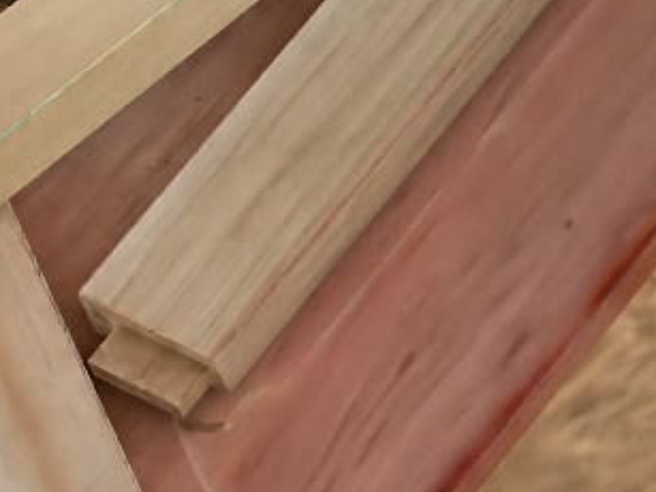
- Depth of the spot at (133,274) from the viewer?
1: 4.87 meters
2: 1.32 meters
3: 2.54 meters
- 3
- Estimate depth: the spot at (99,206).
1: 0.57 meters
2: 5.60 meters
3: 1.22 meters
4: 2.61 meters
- 4
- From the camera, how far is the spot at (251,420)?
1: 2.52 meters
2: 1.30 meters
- 1
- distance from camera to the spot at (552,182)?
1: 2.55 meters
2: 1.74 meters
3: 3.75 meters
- 1
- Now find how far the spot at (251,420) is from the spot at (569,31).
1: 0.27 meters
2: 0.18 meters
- 1
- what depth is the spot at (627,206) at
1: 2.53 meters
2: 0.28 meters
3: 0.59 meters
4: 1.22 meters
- 1
